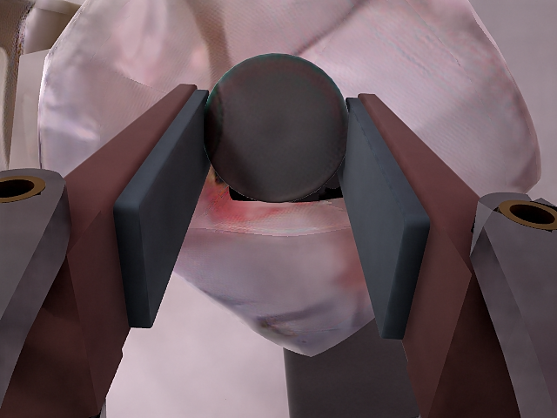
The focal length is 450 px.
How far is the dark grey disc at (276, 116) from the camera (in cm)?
10.0
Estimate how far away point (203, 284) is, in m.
0.465
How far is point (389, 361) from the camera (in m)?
0.481
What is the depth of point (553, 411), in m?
0.024
